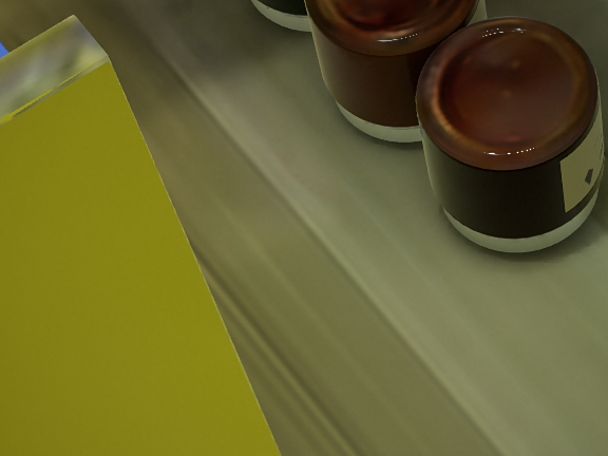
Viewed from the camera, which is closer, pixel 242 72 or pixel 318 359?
pixel 318 359

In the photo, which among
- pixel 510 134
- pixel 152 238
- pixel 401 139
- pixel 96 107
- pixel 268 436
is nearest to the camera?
pixel 96 107

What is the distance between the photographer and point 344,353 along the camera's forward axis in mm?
942

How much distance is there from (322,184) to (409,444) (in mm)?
110

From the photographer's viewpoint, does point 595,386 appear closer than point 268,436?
No

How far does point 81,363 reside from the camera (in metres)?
0.594

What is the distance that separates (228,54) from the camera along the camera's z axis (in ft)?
3.311

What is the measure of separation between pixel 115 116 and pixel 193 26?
19.65 inches

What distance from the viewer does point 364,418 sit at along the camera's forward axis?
3.046 feet

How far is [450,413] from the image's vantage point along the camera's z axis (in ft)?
3.036

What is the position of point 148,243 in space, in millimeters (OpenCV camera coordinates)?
(-33, 3, 570)

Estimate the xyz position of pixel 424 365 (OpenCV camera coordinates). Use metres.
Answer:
(0.042, 0.048, 0.935)

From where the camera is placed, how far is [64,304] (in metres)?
0.568

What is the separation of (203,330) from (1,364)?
0.207 ft

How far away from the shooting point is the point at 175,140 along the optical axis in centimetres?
99.3

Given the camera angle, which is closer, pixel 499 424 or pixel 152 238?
pixel 152 238

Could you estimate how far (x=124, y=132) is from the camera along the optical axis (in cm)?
52.8

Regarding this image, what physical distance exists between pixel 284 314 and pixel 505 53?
0.122 m

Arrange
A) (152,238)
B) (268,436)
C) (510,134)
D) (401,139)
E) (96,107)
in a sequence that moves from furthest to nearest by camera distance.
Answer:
(401,139) > (510,134) > (268,436) > (152,238) > (96,107)

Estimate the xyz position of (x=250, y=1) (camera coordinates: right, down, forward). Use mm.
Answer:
(-20, -86, 1020)

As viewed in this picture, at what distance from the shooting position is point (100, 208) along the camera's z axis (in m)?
0.545

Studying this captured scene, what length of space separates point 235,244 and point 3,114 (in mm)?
471

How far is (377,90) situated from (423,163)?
1.69 inches
